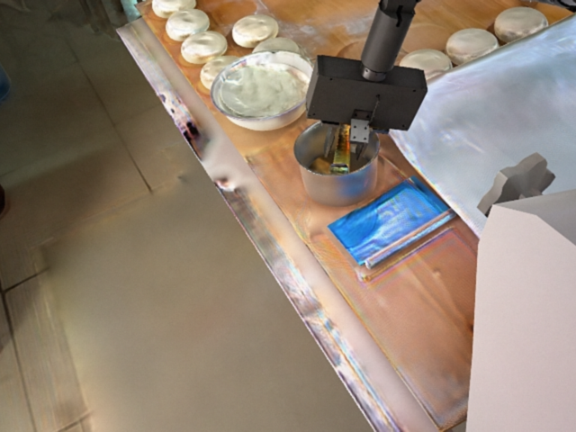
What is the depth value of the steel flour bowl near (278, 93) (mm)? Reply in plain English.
About 1122 millimetres.
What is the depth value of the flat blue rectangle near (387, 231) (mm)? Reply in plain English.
About 897 millimetres.
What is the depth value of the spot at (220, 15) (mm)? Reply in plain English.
About 1392 millimetres.
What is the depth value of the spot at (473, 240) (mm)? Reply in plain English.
About 866 millimetres.
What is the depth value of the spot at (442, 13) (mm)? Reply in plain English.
About 1259 millimetres.
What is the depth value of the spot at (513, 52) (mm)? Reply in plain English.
About 1083 millimetres.
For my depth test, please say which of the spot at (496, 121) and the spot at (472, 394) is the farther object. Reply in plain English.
Looks like the spot at (496, 121).
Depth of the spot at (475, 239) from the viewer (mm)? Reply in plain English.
866 millimetres, roughly.
